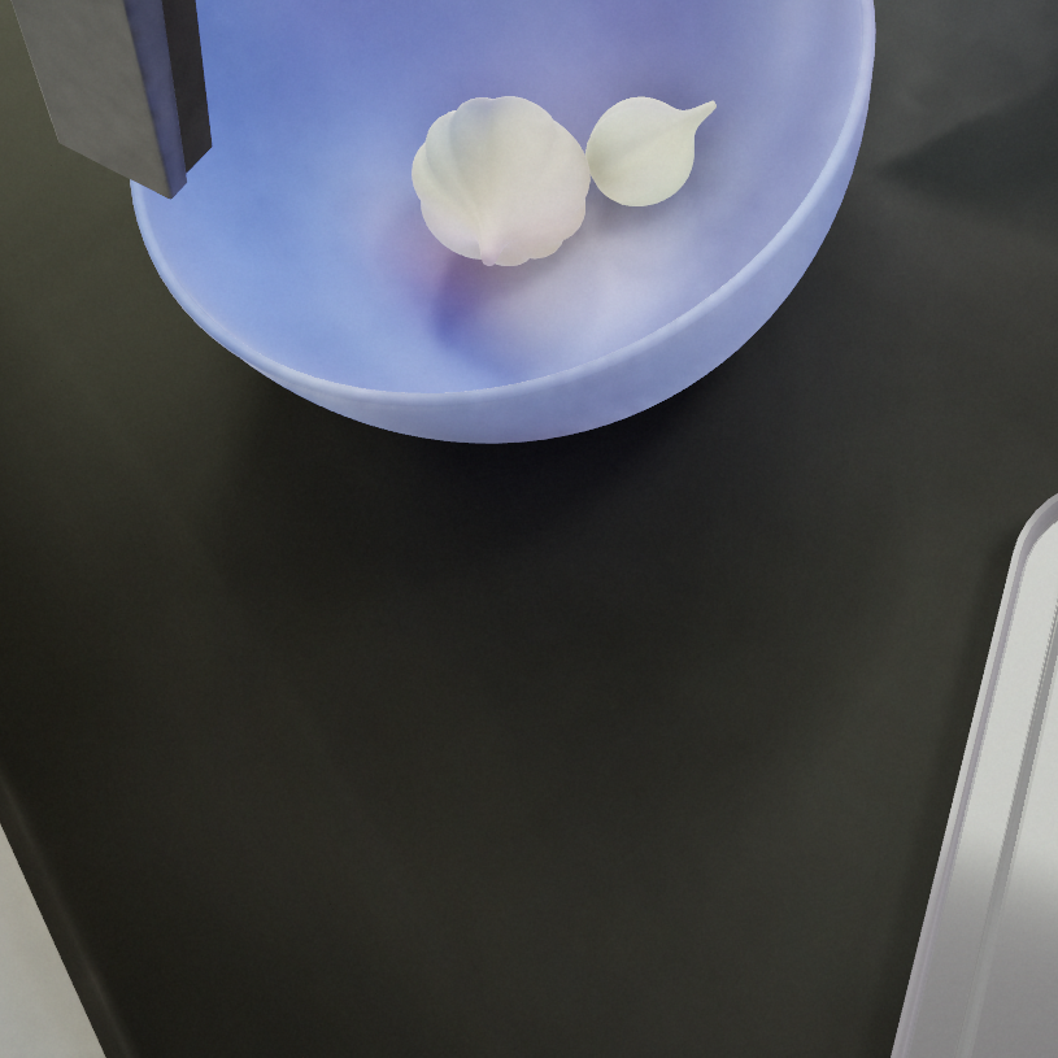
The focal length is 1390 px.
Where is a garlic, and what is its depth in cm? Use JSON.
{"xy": [529, 201], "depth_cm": 30.3}
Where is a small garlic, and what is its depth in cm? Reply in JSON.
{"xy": [651, 135], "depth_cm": 31.0}
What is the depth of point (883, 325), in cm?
31.1
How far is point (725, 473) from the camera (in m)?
0.303
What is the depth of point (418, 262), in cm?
33.5
